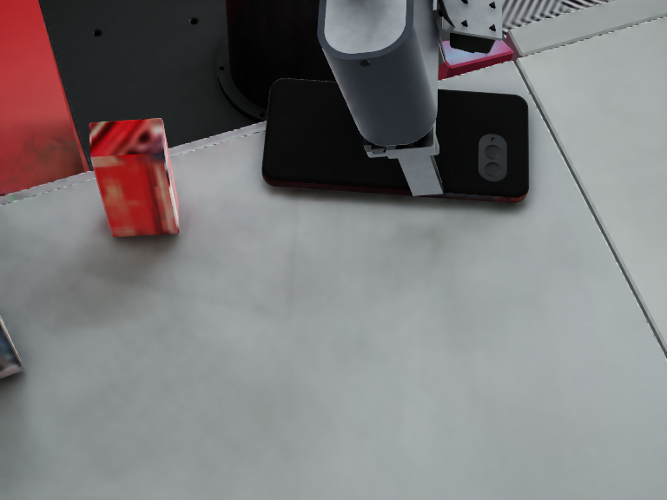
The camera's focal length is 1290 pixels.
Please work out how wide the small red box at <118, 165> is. The real-world width of the small red box at <118, 165> is close to 0.044 m.
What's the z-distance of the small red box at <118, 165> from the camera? The z-distance from the camera to the small red box at <118, 165> is 0.723 m.
